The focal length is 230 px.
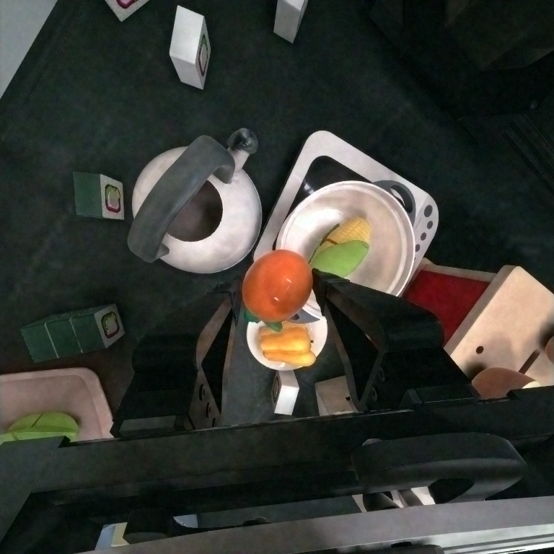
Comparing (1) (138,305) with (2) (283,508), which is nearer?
(1) (138,305)

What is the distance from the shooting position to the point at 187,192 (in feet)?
0.43

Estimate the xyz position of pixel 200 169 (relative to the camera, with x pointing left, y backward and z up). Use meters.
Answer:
(0.044, -0.132, 0.062)

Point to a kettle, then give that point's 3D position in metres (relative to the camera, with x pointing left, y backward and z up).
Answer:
[211,208], at (0.071, -0.246, 0.074)

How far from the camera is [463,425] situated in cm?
5.6

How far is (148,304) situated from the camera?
0.849 ft

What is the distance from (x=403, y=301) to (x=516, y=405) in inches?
1.54

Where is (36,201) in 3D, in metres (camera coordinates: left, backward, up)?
(0.239, -0.227, 0.075)

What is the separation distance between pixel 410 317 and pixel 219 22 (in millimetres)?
313

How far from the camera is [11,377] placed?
0.24m

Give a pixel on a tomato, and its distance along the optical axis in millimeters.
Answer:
(275,273), 122 millimeters

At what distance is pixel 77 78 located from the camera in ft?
0.70

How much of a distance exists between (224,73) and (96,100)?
0.413ft

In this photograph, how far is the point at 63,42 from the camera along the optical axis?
0.680 feet

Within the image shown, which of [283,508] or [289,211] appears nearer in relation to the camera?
[289,211]

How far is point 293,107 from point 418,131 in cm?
14.9

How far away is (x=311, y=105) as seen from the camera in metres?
0.24

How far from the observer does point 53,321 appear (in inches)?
8.49

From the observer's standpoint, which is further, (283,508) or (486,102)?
(283,508)
